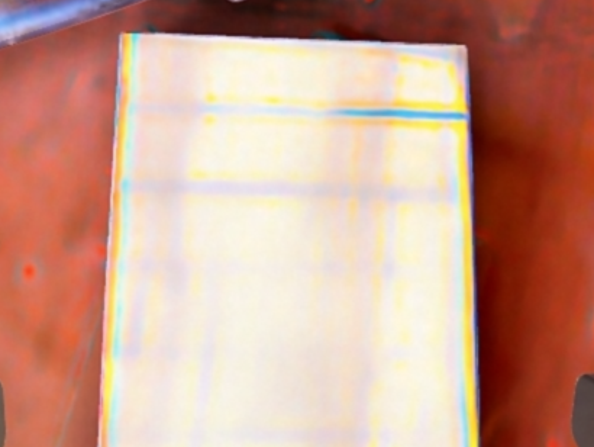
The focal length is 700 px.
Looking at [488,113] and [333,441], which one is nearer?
[333,441]

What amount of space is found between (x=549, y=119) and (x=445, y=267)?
1.94 inches

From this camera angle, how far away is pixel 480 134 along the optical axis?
0.541 feet

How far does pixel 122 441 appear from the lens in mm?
135

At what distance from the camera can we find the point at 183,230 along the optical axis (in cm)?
14.0

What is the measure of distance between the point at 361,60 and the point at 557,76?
0.171 ft

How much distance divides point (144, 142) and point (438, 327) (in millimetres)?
70

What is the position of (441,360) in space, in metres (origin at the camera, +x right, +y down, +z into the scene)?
(0.029, 0.027, 0.143)

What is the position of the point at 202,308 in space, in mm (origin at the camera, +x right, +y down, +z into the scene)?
(-19, 17, 139)

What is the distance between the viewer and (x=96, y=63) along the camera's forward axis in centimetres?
15.7

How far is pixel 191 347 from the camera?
138mm

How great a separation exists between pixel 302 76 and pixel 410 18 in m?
0.037

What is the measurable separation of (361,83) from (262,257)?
0.137 ft

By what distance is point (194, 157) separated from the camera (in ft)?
0.464

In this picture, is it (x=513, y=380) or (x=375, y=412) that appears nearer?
(x=375, y=412)

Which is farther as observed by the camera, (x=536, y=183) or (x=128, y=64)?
(x=536, y=183)

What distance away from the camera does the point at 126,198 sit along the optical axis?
139 mm

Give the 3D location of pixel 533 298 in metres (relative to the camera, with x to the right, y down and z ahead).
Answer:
(0.053, 0.017, 0.163)

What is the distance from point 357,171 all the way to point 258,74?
0.029 m

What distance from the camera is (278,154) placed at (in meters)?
0.143

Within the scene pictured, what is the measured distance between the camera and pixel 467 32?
0.167 meters
